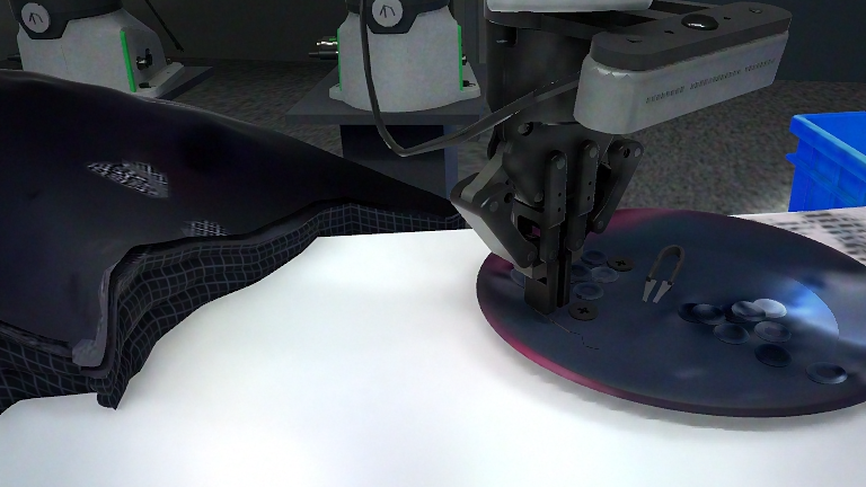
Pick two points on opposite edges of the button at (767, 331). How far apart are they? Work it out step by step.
Actual size ≈ 2.0 cm
Edges: (754, 331), (789, 331)
Apparent size = 789 − 754 = 35 px
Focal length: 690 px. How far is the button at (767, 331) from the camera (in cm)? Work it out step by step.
Distance from the camera = focal length × actual size ÷ apparent size = 690 × 2.0 ÷ 35 = 39.4 cm
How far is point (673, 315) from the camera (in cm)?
43.1
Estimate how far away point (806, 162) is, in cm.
136.2
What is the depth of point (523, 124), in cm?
34.6
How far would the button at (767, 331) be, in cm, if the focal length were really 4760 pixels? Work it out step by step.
Distance from the camera = focal length × actual size ÷ apparent size = 4760 × 2.0 ÷ 35 = 272.0 cm
